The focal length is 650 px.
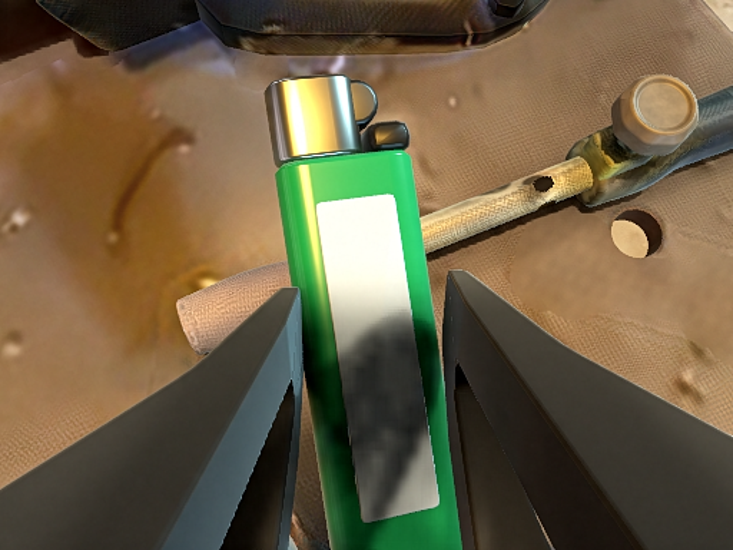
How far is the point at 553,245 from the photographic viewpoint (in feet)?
0.888

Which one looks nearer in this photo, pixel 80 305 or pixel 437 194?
pixel 80 305

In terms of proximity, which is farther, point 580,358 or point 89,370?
point 89,370

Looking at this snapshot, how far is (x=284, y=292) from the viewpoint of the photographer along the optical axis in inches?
3.70

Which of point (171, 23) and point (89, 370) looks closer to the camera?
point (89, 370)

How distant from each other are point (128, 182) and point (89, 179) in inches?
0.61

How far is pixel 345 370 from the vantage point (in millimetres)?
99

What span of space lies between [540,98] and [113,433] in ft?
0.886

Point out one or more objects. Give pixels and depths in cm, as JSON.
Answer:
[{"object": "gas torch", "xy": [599, 171], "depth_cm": 24.4}]

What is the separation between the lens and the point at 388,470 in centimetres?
10.0

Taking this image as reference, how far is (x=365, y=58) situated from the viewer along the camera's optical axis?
29.2 centimetres

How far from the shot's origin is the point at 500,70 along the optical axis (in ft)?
0.954

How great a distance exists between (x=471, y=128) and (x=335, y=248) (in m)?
0.200

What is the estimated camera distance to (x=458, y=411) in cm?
8.8

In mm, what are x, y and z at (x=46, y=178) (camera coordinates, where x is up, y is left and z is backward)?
(40, 131, -265)

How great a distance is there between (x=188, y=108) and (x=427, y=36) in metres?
0.108

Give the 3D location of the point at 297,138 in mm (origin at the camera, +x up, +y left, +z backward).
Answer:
(21, 11, -100)

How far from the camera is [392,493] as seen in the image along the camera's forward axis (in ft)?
0.330
